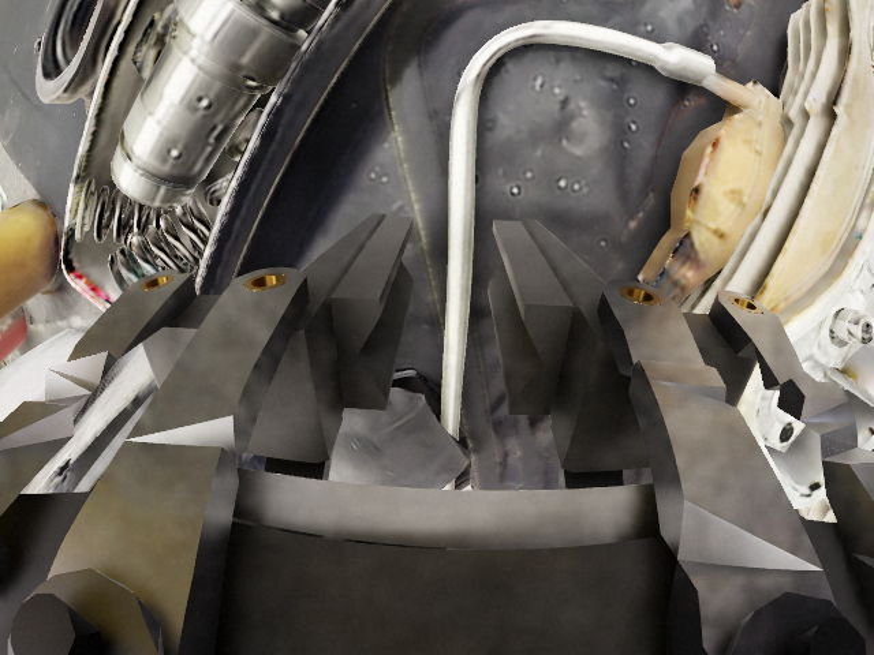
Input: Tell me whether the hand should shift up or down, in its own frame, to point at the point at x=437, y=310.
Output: down
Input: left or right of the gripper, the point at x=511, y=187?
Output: right
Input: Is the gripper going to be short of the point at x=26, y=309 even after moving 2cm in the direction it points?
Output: yes
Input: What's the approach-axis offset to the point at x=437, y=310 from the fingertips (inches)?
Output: 1.1
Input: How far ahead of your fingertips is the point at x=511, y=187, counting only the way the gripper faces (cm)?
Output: 2.8
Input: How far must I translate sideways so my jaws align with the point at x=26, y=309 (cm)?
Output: left: 27.5
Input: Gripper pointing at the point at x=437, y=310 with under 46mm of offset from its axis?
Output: yes
